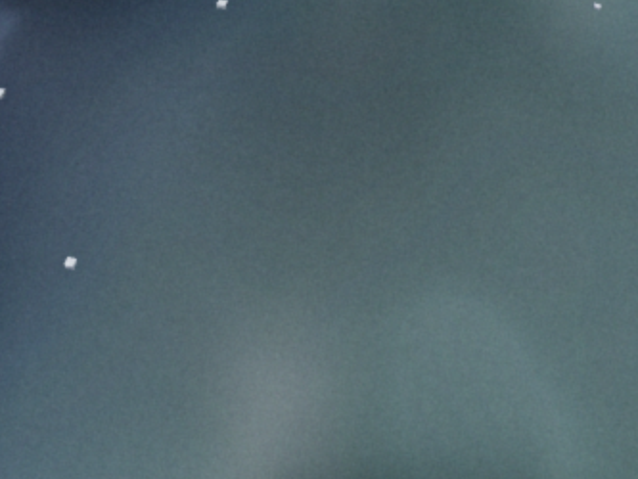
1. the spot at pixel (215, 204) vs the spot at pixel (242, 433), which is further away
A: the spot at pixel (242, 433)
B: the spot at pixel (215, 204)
B: the spot at pixel (215, 204)
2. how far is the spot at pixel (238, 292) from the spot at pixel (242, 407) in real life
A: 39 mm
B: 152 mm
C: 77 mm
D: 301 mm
A: 39 mm
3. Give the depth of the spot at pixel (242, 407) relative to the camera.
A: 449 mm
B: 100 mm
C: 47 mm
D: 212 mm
D: 212 mm
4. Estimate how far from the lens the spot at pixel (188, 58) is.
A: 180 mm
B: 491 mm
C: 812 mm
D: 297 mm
D: 297 mm
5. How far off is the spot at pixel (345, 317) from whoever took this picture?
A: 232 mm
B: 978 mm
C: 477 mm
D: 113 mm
A: 232 mm
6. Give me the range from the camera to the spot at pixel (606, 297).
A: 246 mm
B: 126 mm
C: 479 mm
A: 246 mm
